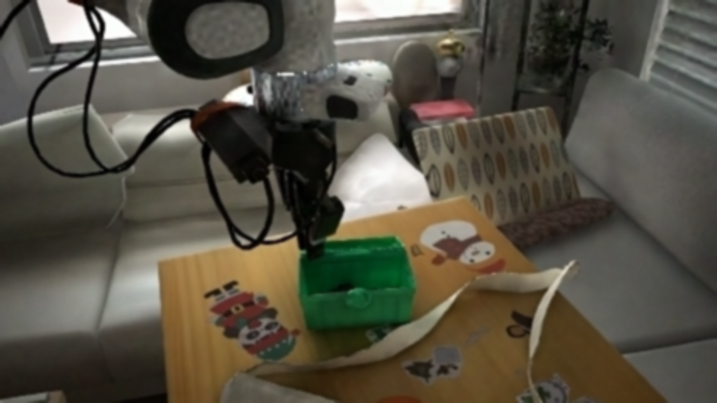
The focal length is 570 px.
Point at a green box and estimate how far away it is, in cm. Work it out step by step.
Pixel: (391, 283)
Edges: (298, 287), (412, 277)
Apparent size = sqrt((412 - 298)^2 + (287 - 277)^2) = 114 px
Actual size: about 14.1 cm
Depth = focal length * actual size / apparent size = 570 * 14.1 / 114 = 70.5 cm
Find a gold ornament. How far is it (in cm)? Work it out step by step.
Pixel: (448, 52)
Edges: (435, 65), (463, 65)
Apparent size = 463 - 435 = 28 px
Actual size: about 11.2 cm
Depth = focal length * actual size / apparent size = 570 * 11.2 / 28 = 228.0 cm
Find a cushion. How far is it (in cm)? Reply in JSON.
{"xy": [588, 207], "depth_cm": 176.7}
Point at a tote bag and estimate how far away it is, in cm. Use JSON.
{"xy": [387, 349], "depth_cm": 65.2}
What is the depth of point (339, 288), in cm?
72.2
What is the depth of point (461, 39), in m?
2.37
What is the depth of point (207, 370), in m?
0.65
